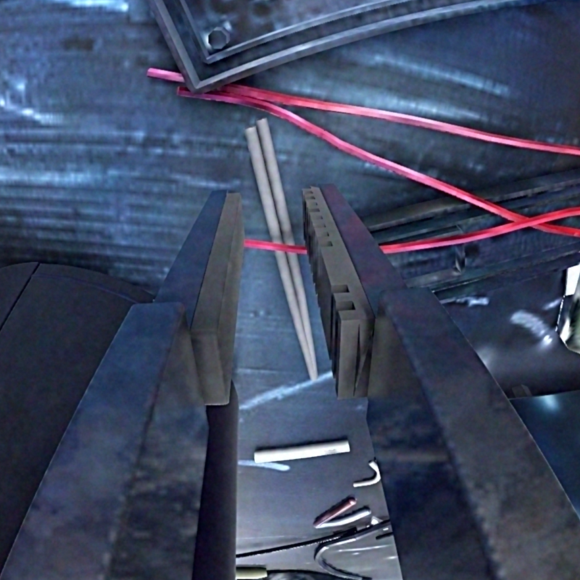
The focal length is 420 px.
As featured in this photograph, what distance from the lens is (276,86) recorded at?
9.2 cm

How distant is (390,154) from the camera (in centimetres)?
10.5

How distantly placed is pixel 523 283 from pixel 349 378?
0.384 feet

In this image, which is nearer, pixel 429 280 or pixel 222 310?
pixel 222 310

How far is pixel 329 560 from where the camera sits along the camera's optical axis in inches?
13.75

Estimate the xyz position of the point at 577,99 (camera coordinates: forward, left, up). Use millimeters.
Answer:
(94, -84, 54)

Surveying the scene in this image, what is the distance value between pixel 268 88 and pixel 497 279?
91mm

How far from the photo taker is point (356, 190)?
11.1 cm

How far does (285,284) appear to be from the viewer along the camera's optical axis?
126 millimetres

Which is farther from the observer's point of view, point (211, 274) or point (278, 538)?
point (278, 538)

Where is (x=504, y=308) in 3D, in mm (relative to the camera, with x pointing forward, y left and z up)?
(144, -80, -7)

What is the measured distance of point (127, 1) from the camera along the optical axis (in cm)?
7.5

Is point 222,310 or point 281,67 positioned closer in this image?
point 222,310

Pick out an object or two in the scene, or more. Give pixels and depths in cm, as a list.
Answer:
- red wires (209, 94): 8.5 cm
- thin light grey rods (257, 151): 9.9 cm

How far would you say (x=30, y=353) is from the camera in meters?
0.084

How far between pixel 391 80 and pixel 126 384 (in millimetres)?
92

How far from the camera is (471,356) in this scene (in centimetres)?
3.3
